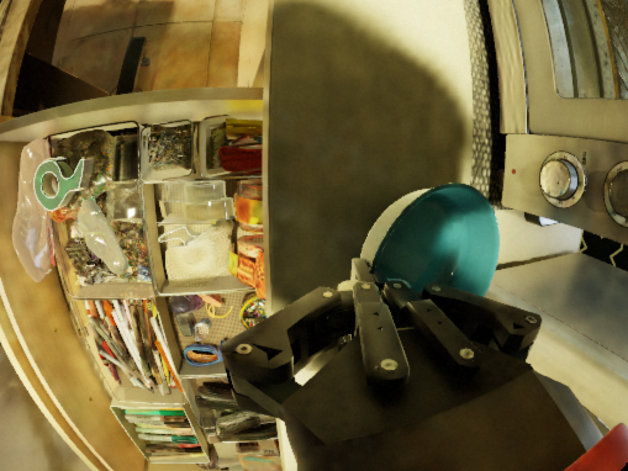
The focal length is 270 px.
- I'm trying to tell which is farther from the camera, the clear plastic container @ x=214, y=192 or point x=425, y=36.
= clear plastic container @ x=214, y=192
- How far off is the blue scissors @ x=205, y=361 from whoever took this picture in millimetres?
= 399
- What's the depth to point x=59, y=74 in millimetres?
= 312
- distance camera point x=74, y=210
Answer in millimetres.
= 258
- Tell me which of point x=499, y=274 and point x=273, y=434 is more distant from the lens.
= point x=273, y=434
